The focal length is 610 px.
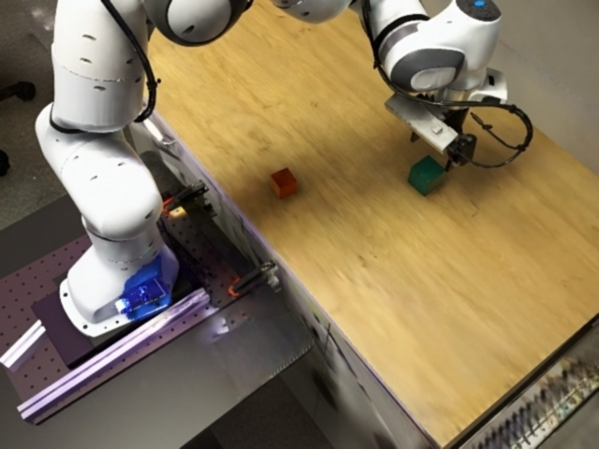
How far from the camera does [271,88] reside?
1.39 meters

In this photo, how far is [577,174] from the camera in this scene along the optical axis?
127.3 centimetres

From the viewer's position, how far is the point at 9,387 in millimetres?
1094

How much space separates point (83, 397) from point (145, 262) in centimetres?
27.4

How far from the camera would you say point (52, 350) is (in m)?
1.12

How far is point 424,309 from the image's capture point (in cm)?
109.9

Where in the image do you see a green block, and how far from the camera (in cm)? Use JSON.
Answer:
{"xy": [427, 181], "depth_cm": 119.2}

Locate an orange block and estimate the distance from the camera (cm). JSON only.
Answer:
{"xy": [284, 185], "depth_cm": 119.1}

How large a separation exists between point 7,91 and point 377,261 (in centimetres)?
194.7

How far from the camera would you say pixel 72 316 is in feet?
3.65

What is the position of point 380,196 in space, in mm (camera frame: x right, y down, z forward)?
(164, -56, 1231)

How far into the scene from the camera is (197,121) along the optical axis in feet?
4.36

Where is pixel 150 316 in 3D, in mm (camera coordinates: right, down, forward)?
(-282, 174, 1149)

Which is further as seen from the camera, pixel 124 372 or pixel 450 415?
pixel 124 372

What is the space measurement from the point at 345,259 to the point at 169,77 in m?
0.61

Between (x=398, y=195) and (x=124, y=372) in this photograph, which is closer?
(x=124, y=372)

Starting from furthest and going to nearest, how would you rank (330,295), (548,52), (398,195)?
(548,52) > (398,195) > (330,295)

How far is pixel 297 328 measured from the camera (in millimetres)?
1167

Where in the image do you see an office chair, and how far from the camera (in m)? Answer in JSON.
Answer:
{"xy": [21, 87], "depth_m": 2.470}

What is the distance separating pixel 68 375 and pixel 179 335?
203 mm
